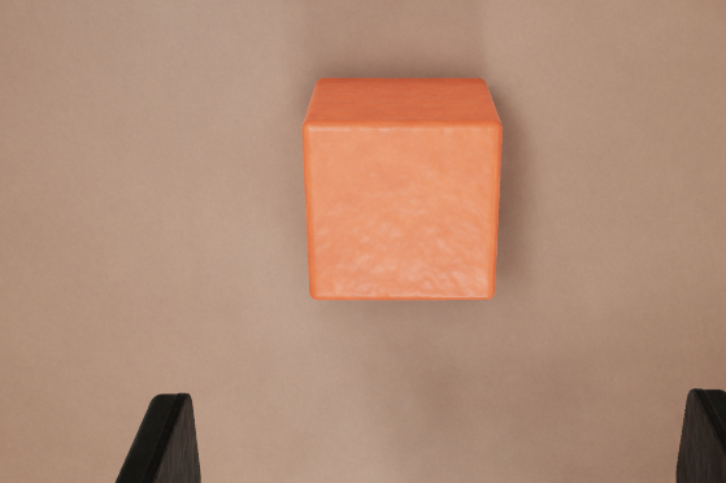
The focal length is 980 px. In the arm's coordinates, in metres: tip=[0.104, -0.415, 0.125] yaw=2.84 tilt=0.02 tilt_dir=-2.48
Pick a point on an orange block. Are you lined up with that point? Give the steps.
Orange block: pixel (378, 231)
Where the gripper would land: (425, 234)
Offset right in the picture: about -0.012 m
Offset up in the picture: about 0.002 m
Picture right, in the arm's axes = (cos(yaw), sin(yaw)) = (cos(2.84), sin(2.84)) = (-0.955, 0.297)
Picture up, in the arm's axes = (-sin(yaw), cos(yaw)) = (-0.297, -0.955)
Move = offset right * picture right + offset up * picture up = -0.012 * (-0.955, 0.297) + 0.002 * (-0.297, -0.955) = (0.011, -0.005) m
Goal = tip + move = (0.104, -0.415) + (0.011, -0.005) = (0.115, -0.420) m
Length of the move = sqrt(0.011^2 + (-0.005)^2) = 0.012 m
Lined up (within 0.02 m)? 0.012 < 0.02, so yes
